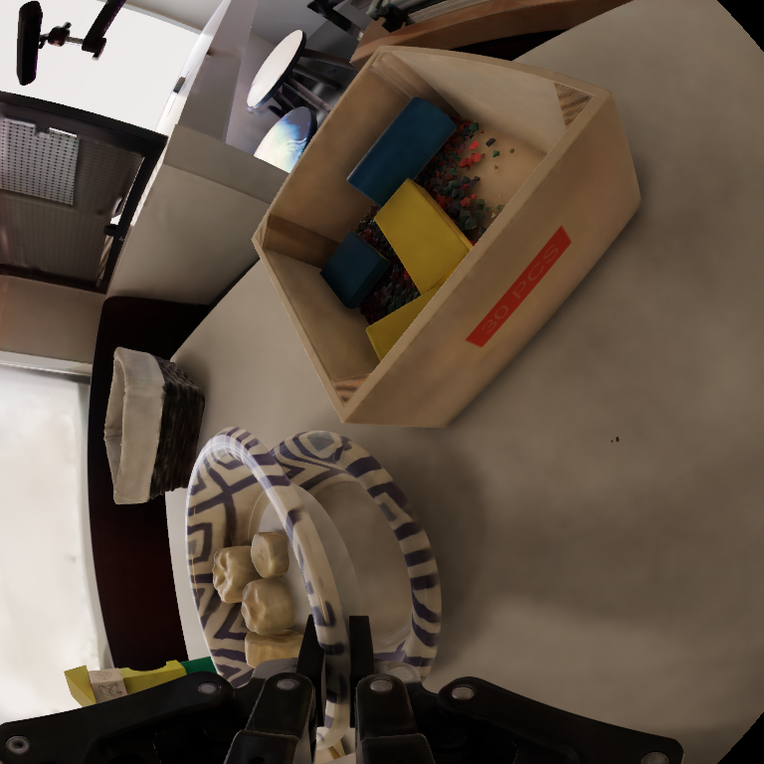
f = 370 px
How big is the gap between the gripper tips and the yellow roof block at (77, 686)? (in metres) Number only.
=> 0.276
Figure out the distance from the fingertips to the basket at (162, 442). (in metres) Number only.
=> 0.295
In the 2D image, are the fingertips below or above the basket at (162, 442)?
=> below
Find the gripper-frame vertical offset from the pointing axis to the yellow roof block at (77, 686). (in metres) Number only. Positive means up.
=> -0.150
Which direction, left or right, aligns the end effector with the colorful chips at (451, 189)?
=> right
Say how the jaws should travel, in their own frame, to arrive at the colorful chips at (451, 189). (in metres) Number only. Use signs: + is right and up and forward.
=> +0.054, +0.190, +0.027
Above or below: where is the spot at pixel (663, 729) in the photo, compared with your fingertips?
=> below
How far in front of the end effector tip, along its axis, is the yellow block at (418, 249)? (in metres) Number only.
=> 0.026
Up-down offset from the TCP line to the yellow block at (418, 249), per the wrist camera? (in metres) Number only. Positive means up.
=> +0.154
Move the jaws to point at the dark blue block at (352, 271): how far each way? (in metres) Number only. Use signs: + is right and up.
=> +0.006, +0.155
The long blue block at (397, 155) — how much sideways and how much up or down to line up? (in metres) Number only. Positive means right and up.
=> +0.028, +0.207
